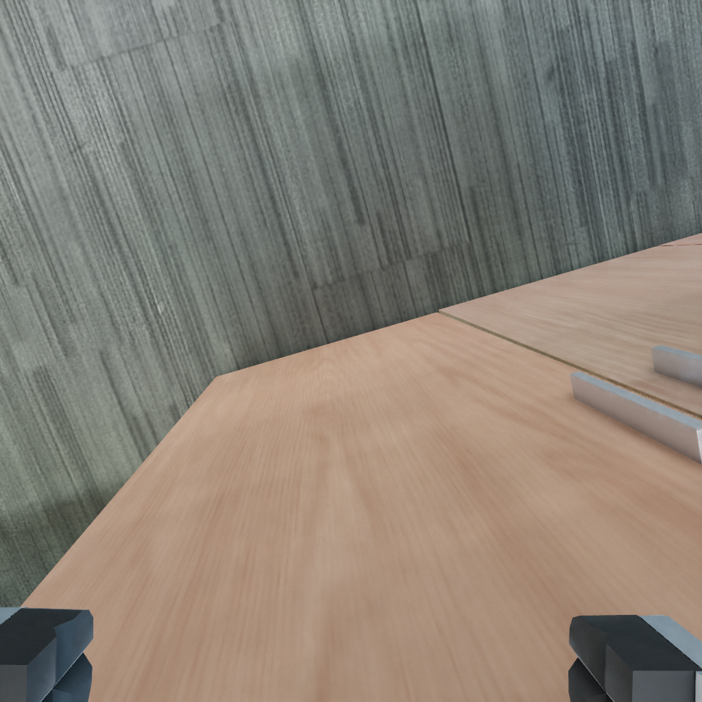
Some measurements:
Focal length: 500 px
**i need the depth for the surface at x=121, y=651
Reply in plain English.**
Roughly 0.245 m from the viewpoint.

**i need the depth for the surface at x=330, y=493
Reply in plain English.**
Roughly 0.347 m from the viewpoint.

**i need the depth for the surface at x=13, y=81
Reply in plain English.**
Roughly 0.883 m from the viewpoint.

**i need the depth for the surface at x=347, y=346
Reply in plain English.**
Roughly 0.874 m from the viewpoint.

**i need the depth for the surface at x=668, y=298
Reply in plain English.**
Roughly 0.583 m from the viewpoint.

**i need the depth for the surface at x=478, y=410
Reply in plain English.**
Roughly 0.418 m from the viewpoint.

